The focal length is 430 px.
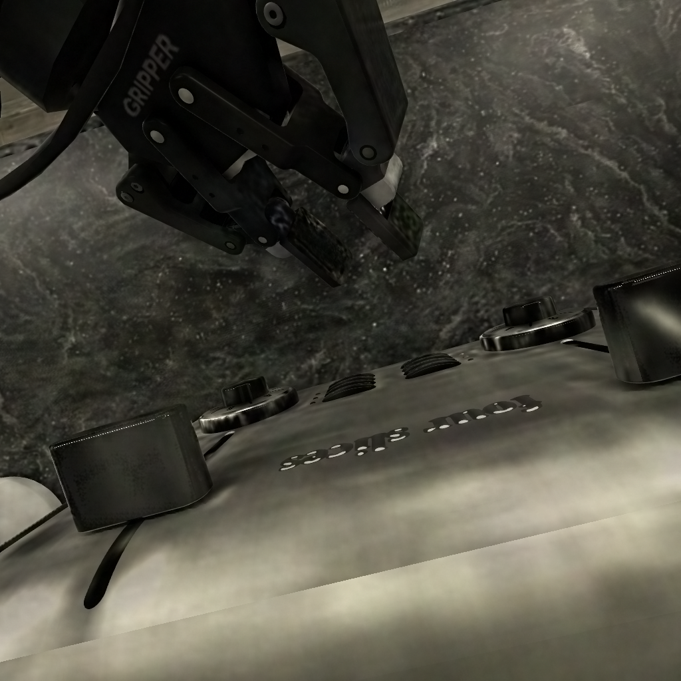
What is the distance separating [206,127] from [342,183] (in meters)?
0.051

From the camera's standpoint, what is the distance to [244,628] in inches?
3.04

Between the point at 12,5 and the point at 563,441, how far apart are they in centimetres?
16.2

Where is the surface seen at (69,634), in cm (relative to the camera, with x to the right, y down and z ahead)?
(-5.3, 5.7, 8.4)

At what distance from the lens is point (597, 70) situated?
0.764 ft

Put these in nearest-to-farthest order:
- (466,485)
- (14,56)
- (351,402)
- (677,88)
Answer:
(466,485)
(14,56)
(351,402)
(677,88)

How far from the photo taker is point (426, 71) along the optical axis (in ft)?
0.784

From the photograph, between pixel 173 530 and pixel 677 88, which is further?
pixel 677 88

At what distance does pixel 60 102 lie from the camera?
0.131 metres

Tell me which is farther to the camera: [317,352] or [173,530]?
[317,352]

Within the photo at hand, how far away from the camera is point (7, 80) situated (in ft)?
0.429

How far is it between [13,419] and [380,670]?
0.292m

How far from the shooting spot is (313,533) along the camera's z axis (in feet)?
0.282

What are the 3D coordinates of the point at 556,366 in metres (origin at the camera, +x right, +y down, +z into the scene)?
(0.069, 0.008, 0.138)

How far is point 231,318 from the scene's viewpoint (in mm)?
257

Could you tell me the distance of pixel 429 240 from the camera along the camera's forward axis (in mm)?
246

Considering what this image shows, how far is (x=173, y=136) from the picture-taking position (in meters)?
0.150

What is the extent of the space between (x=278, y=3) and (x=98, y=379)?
0.233m

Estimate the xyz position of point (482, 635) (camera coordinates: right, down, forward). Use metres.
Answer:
(0.023, 0.048, 0.070)

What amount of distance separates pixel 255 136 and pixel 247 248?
117 mm

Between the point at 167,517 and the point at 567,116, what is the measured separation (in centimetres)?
26.8

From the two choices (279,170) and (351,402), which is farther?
(279,170)

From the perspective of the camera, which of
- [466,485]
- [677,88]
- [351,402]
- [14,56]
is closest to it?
[466,485]
